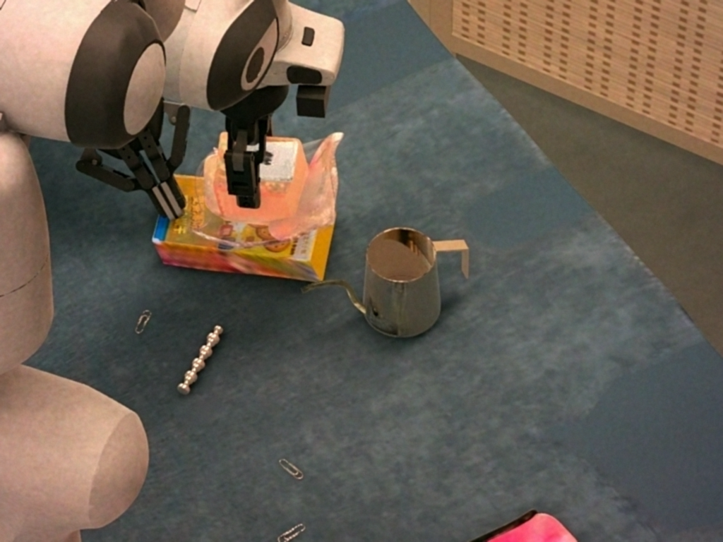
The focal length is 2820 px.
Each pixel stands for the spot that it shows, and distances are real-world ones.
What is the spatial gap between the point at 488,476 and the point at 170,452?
292 mm

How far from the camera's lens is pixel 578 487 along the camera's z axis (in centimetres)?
255.6

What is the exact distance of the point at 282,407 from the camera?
2617mm

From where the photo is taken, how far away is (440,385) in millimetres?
2629

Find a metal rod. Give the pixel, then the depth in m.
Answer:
(207, 348), 2.647 m

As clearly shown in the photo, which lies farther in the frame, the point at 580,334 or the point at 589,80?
the point at 589,80

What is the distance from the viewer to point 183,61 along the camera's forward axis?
92.34 inches

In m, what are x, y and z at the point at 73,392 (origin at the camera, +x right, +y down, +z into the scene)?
(-0.219, 0.092, 2.140)

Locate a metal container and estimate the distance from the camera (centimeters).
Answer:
(407, 298), 262.3 centimeters

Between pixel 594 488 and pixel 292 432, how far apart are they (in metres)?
0.283

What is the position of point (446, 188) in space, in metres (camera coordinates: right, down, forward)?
(0.084, -0.081, 2.779)

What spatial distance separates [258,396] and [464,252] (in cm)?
23.8

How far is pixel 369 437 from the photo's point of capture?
8.511ft

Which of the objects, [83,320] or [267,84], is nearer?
[267,84]

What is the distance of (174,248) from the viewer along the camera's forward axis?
270.2cm

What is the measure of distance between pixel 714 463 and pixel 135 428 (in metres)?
0.655

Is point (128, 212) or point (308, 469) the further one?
point (128, 212)

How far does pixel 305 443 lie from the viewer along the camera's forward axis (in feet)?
8.500

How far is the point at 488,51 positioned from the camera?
12.370 feet
